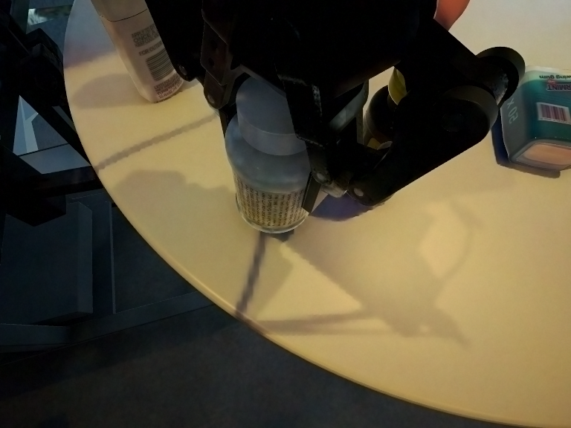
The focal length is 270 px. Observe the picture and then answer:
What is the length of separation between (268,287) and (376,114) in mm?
134

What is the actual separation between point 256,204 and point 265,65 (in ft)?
0.256

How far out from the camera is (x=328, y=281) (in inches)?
7.88

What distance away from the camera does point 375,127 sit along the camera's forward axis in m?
0.162

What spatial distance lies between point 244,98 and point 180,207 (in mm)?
126

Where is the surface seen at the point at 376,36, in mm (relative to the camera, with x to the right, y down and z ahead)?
(22, -43, 66)

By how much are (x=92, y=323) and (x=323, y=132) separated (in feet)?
4.174

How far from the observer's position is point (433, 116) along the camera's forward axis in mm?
69

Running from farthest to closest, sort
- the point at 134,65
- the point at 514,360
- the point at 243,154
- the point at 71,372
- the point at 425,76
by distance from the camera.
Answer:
the point at 71,372
the point at 134,65
the point at 514,360
the point at 243,154
the point at 425,76

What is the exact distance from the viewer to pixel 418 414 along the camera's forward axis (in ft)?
3.486

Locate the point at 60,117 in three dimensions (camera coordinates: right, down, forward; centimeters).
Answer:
(-92.2, -39.8, 112.7)

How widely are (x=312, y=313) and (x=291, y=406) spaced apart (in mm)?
1088

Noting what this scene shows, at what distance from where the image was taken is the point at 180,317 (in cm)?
115.5

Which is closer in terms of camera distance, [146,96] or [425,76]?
[425,76]

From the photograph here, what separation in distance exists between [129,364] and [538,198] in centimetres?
132.2

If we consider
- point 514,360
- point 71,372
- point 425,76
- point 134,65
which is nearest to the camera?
point 425,76

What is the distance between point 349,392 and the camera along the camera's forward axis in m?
1.079

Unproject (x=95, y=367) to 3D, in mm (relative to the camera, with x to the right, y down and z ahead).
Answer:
(-735, 594, 1063)

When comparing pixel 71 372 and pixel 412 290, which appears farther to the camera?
pixel 71 372

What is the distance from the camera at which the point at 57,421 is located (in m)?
0.988

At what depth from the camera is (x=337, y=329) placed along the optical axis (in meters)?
0.187

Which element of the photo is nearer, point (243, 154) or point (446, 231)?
point (243, 154)

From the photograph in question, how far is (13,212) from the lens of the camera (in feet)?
1.042
